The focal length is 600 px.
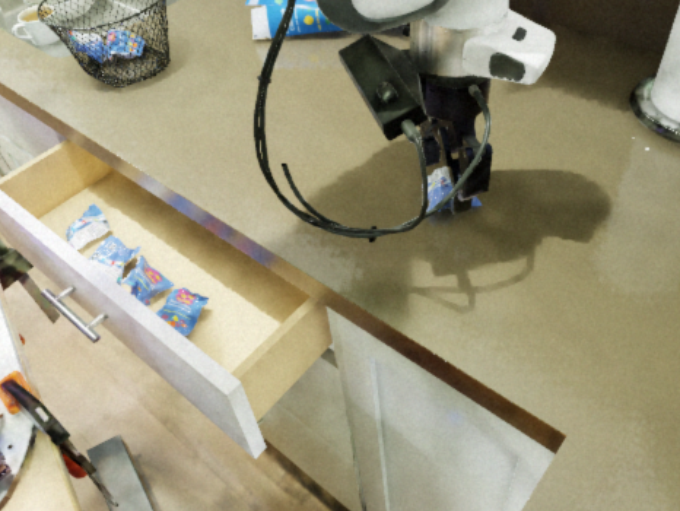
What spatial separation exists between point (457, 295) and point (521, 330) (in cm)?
7.1

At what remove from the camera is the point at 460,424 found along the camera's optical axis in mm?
669

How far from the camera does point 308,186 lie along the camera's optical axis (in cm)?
73.8

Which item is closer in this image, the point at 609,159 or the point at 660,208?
the point at 660,208

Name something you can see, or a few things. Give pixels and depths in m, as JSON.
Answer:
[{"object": "black mesh bin", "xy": [104, 78], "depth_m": 0.923}]

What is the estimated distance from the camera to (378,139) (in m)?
0.79

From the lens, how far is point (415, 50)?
54.5cm

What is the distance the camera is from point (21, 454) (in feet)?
1.91

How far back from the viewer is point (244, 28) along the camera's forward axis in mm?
1023

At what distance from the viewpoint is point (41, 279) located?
195.8cm

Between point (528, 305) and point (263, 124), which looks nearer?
point (263, 124)

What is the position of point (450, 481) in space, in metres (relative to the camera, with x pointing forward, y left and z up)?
(0.801, -0.145, -0.292)

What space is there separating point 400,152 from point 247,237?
22.7cm

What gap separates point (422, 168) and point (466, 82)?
0.11 metres

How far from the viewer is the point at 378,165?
2.466 ft

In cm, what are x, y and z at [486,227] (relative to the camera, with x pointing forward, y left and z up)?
(66.7, -16.4, 3.4)

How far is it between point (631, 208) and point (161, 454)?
1276mm
